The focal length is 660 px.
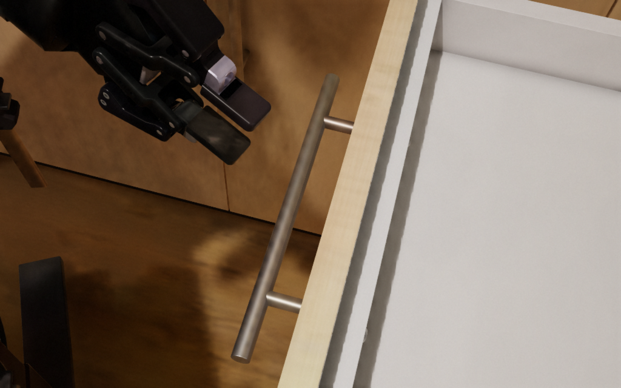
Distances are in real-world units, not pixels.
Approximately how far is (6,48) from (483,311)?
0.784 meters

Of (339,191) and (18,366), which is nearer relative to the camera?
(339,191)

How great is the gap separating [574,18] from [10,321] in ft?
3.369

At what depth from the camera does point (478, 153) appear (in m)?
0.473

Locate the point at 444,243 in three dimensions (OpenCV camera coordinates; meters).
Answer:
(0.088, 0.032, 0.434)

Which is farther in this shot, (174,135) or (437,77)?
(174,135)

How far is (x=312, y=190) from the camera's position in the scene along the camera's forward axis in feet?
3.353

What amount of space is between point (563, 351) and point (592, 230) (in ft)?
0.300

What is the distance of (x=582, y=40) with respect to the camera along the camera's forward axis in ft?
1.572

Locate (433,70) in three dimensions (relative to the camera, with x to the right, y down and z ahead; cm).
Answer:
(9.6, -9.6, 51.2)

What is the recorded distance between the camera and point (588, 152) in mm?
478

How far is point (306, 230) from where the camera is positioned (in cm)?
113.5

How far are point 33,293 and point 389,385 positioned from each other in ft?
2.837

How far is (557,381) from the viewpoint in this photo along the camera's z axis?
0.390m

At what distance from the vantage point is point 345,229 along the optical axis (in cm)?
34.0

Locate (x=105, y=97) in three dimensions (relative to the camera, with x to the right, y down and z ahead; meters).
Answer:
(-0.135, -0.064, 0.437)

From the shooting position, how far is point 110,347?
1.121m

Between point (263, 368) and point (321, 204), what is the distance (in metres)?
0.302

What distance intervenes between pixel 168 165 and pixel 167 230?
21.0cm

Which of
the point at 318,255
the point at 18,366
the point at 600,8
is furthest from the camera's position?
the point at 18,366

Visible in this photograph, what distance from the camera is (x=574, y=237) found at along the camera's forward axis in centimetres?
44.1

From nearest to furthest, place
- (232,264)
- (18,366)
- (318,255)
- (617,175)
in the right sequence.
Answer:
1. (318,255)
2. (617,175)
3. (18,366)
4. (232,264)

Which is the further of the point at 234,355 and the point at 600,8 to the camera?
the point at 600,8
